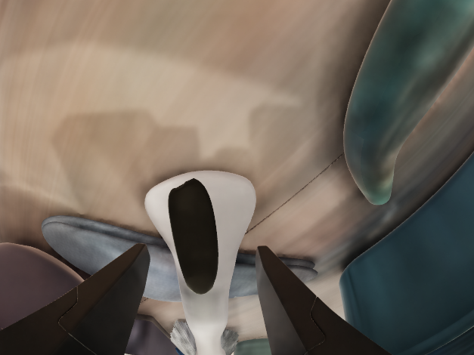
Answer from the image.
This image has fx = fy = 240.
pixel (42, 140) forward separation from the gripper tips along the tool axis: 1cm
pixel (42, 140) alignment move from the gripper axis: left 7cm, then up 5cm
pixel (151, 79) depth value: 7cm
pixel (151, 79) L/R of the gripper: left
gripper line to pixel (151, 79), vertical (wrist cam): up 7cm
